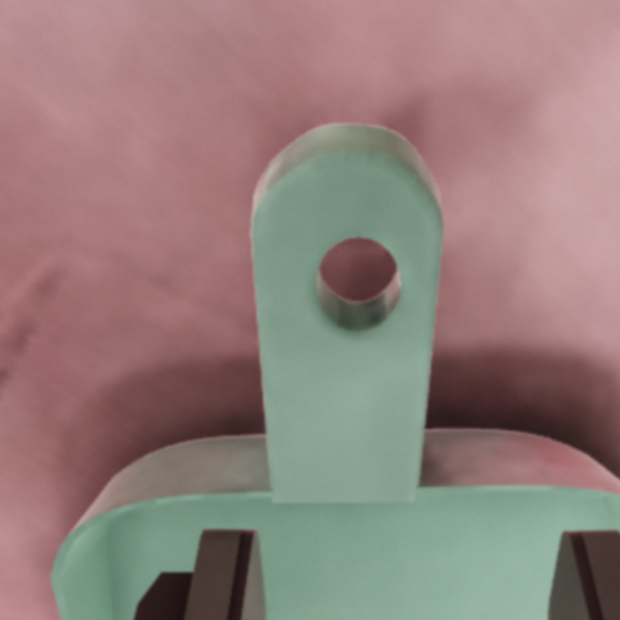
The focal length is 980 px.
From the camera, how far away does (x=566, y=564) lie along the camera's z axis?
0.398ft

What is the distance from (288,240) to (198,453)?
7.4cm

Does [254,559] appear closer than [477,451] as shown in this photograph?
Yes

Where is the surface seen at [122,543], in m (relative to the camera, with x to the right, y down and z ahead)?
(-0.044, 0.054, 0.227)

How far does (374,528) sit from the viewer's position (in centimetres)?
22.4

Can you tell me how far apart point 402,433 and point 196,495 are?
0.141 ft

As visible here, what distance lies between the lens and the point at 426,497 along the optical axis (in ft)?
0.716

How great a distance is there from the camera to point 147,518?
22.3 centimetres

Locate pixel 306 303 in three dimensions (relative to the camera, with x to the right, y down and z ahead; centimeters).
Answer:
(0.0, -0.1, 15.2)

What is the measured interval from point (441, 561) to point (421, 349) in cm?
9.0

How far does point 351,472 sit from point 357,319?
0.118 ft

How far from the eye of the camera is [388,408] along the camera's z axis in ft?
0.553

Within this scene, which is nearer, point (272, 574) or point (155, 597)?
point (155, 597)

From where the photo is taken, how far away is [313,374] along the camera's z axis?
0.535ft

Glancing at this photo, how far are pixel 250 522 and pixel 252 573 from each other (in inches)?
4.12

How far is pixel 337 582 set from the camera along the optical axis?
0.768 ft

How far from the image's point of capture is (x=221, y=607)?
0.370ft

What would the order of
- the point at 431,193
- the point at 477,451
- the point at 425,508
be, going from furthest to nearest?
the point at 425,508 → the point at 477,451 → the point at 431,193

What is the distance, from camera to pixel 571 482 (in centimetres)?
18.5

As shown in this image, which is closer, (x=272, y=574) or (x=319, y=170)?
(x=319, y=170)

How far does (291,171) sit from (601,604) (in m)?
0.070

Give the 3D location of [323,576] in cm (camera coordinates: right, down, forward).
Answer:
(0.3, 6.4, 23.3)

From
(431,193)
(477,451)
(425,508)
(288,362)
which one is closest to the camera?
(431,193)
